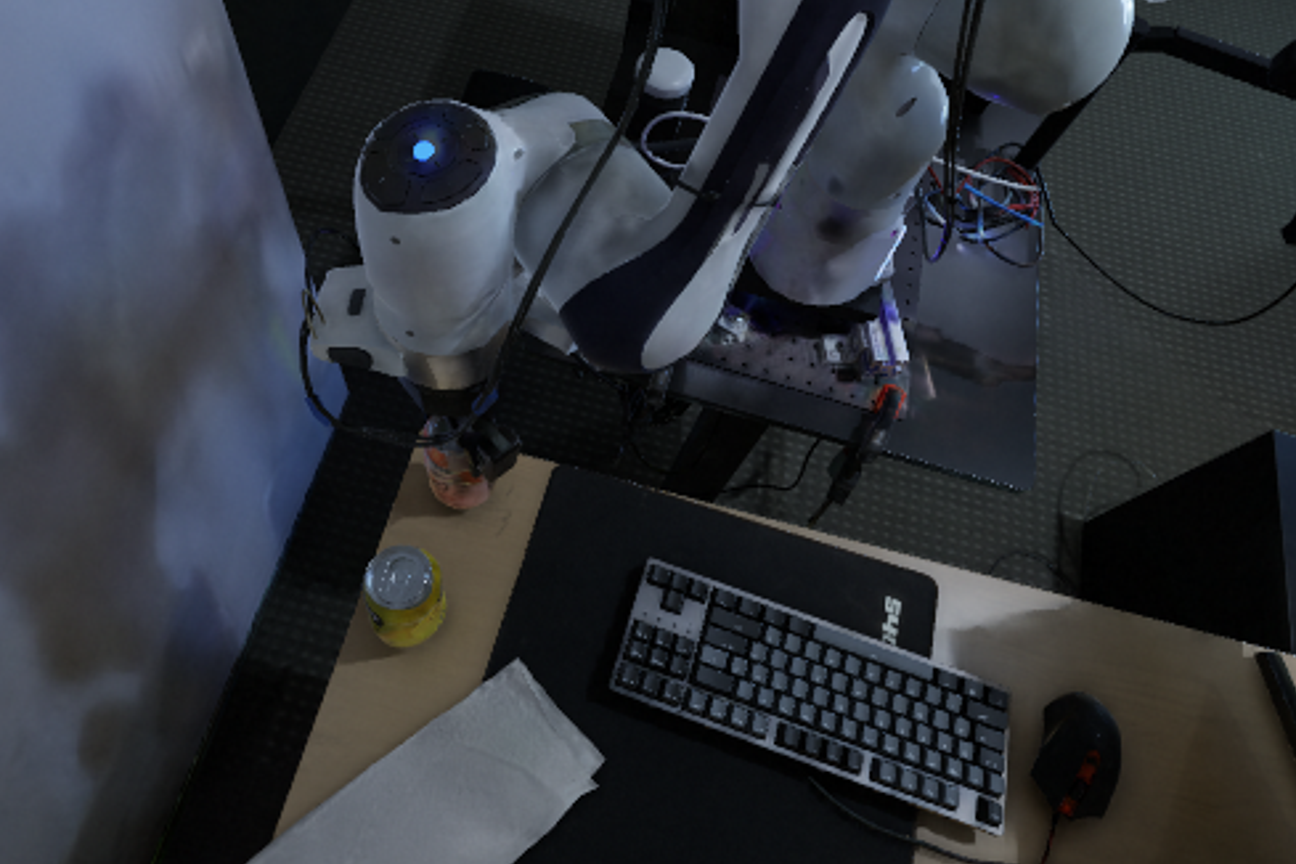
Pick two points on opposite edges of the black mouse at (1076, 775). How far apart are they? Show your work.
Actual size ≈ 11.3 cm
Edge pixels: (1076, 691), (1076, 821)
Apparent size = 821 - 691 = 130 px
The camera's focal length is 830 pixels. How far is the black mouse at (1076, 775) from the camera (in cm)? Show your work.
Depth = focal length × actual size / apparent size = 830 × 11.3 / 130 = 72.1 cm
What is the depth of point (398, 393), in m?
1.728
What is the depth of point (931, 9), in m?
0.618
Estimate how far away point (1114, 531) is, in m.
1.634
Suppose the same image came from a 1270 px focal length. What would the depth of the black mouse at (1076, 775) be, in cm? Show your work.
Depth = focal length × actual size / apparent size = 1270 × 11.3 / 130 = 110.4 cm
